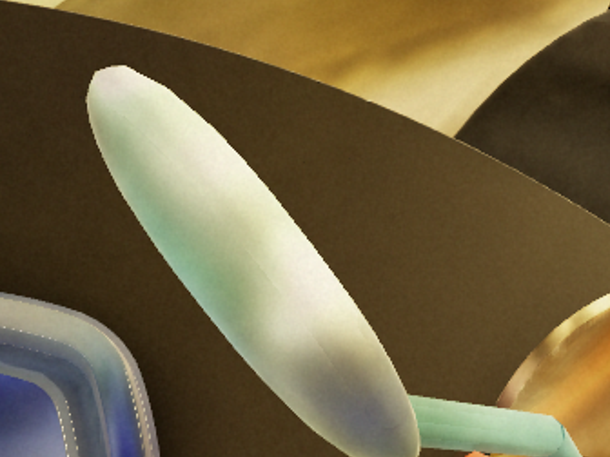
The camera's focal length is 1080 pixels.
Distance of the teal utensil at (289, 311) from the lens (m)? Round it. ~0.16 meters
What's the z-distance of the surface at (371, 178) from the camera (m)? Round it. ~0.43 meters
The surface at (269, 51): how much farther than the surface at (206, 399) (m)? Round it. ~0.98 meters
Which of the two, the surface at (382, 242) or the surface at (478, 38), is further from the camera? the surface at (478, 38)
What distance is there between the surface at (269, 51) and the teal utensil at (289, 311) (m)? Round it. ~1.23 meters
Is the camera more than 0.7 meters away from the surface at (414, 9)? yes
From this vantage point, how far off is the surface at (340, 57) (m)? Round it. ~1.37 meters
